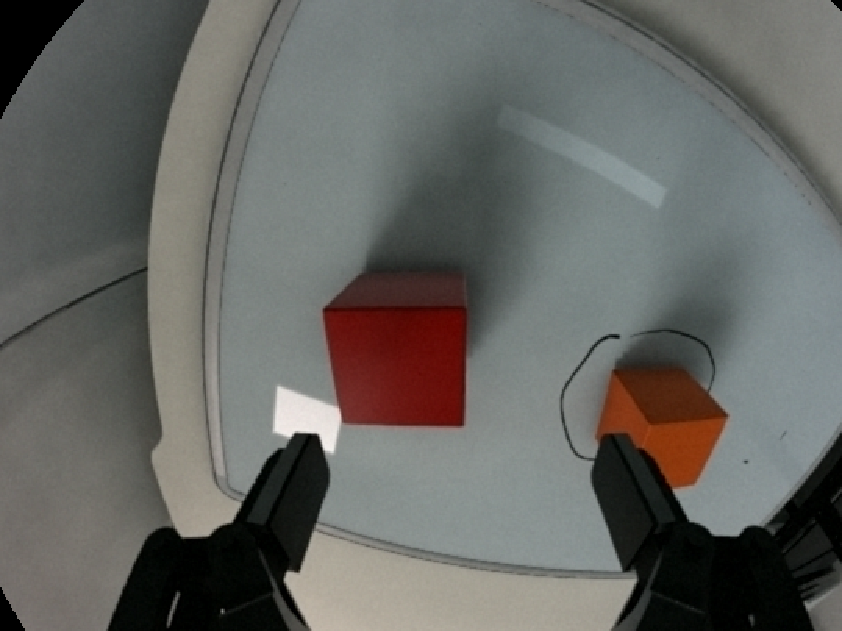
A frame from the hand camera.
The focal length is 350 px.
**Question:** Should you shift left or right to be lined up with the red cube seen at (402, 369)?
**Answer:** My answer: left.

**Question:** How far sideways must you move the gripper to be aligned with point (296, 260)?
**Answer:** Best guess: 80 mm to the left.

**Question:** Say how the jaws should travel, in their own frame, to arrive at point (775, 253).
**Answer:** The TCP reaches point (775, 253) after a tool-frame translation of 193 mm to the right, 63 mm up and 76 mm forward.

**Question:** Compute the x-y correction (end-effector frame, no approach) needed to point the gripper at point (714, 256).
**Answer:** That's 139 mm to the right and 53 mm up.

